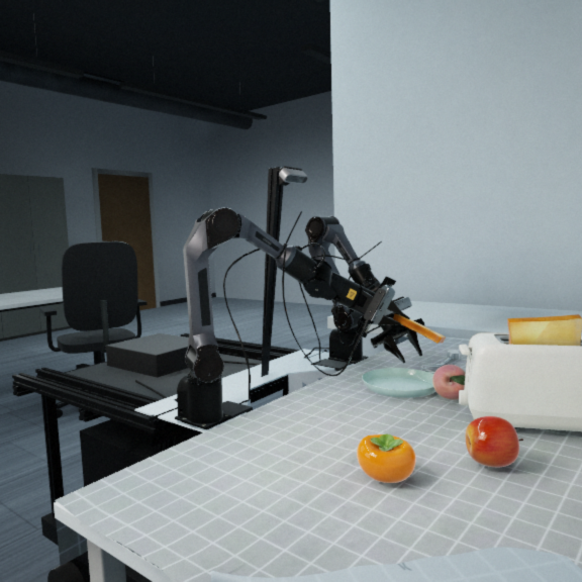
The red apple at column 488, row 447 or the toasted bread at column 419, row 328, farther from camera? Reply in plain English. Between the red apple at column 488, row 447 and the toasted bread at column 419, row 328, the greater distance from the camera belongs to the toasted bread.
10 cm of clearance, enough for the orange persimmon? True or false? true
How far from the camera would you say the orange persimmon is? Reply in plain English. In camera coordinates, the orange persimmon has a depth of 73.3 cm.
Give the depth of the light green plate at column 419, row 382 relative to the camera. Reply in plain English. In this image, the depth of the light green plate at column 419, row 382 is roughly 123.2 cm.
